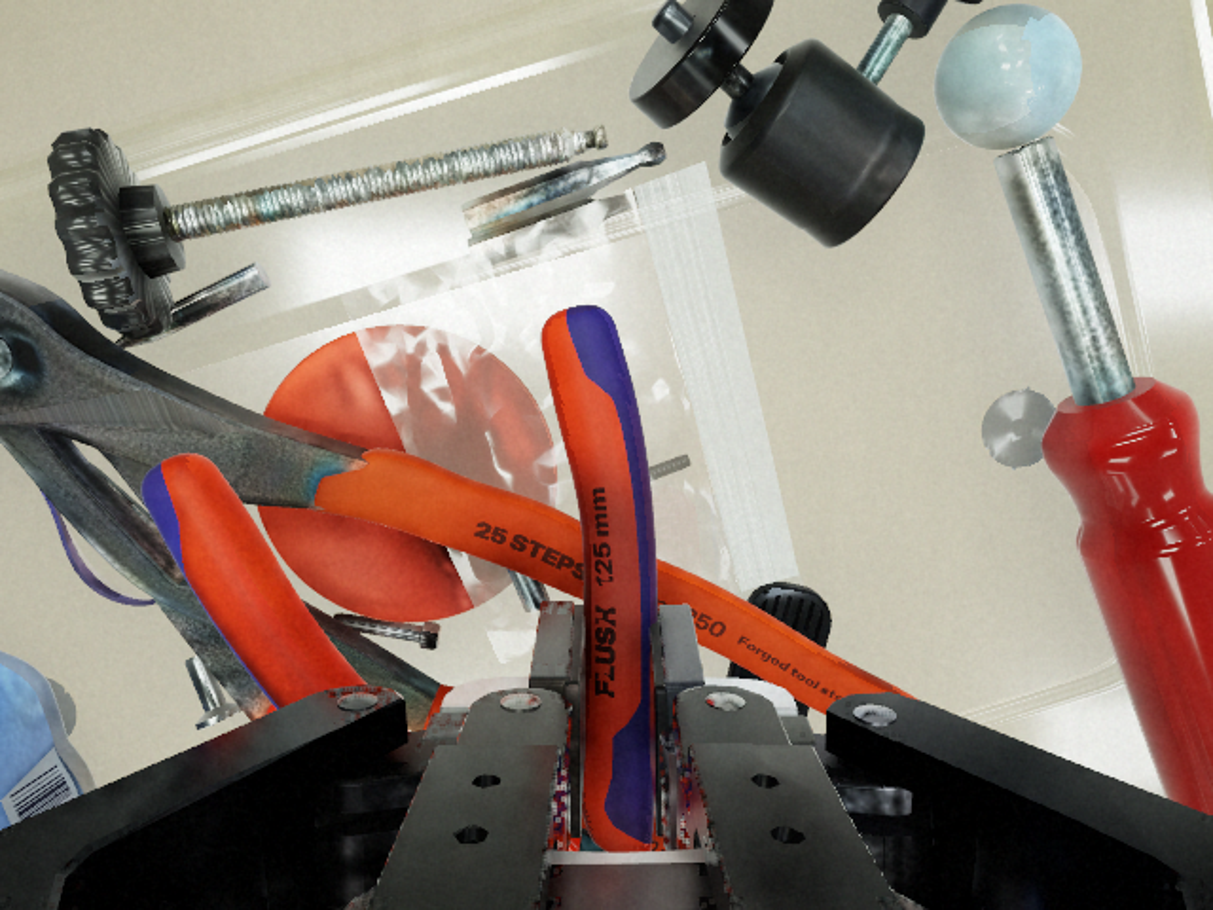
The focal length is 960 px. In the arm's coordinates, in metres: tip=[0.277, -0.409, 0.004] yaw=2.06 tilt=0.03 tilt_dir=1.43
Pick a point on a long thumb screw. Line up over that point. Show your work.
Long thumb screw: at (126, 239)
Spot straight below the gripper: (612, 610)
Offset right in the image: about -0.085 m
Offset up in the image: about 0.069 m
Image right, in the arm's axes = (cos(yaw), sin(yaw)) = (cos(2.06), sin(2.06)) = (-0.470, 0.883)
Image up, in the arm's axes = (-sin(yaw), cos(yaw)) = (-0.883, -0.470)
Move = offset right * image right + offset up * image up = -0.085 * (-0.470, 0.883) + 0.069 * (-0.883, -0.470) = (-0.021, -0.107) m
Goal = tip + move = (0.277, -0.409) + (-0.021, -0.107) = (0.256, -0.516) m
Distance to move = sqrt((-0.021)^2 + (-0.107)^2) = 0.109 m
Lined up before moving (within 0.02 m)? 0.109 >= 0.02, so no
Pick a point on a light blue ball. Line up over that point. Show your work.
Light blue ball: at (1026, 63)
Spot straight below the gripper: (612, 610)
Offset right in the image: about 0.071 m
Offset up in the image: about 0.100 m
Image right, in the arm's axes = (cos(yaw), sin(yaw)) = (cos(2.06), sin(2.06)) = (-0.470, 0.883)
Image up, in the arm's axes = (-sin(yaw), cos(yaw)) = (-0.883, -0.470)
Move = offset right * image right + offset up * image up = 0.071 * (-0.470, 0.883) + 0.100 * (-0.883, -0.470) = (-0.122, 0.016) m
Goal = tip + move = (0.277, -0.409) + (-0.122, 0.016) = (0.155, -0.393) m
Distance to move = sqrt((-0.122)^2 + 0.016^2) = 0.123 m
Lined up before moving (within 0.02 m)? 0.123 >= 0.02, so no
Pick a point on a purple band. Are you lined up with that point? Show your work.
Purple band: at (105, 592)
Spot straight below the gripper: (612, 610)
Offset right in the image: about -0.105 m
Offset up in the image: about -0.002 m
Image right, in the arm's axes = (cos(yaw), sin(yaw)) = (cos(2.06), sin(2.06)) = (-0.470, 0.883)
Image up, in the arm's axes = (-sin(yaw), cos(yaw)) = (-0.883, -0.470)
Move = offset right * image right + offset up * image up = -0.105 * (-0.470, 0.883) + (-0.002) * (-0.883, -0.470) = (0.051, -0.092) m
Goal = tip + move = (0.277, -0.409) + (0.051, -0.092) = (0.328, -0.501) m
Distance to move = sqrt(0.051^2 + (-0.092)^2) = 0.105 m
Lined up (within 0.02 m)? 0.105 >= 0.02, so no
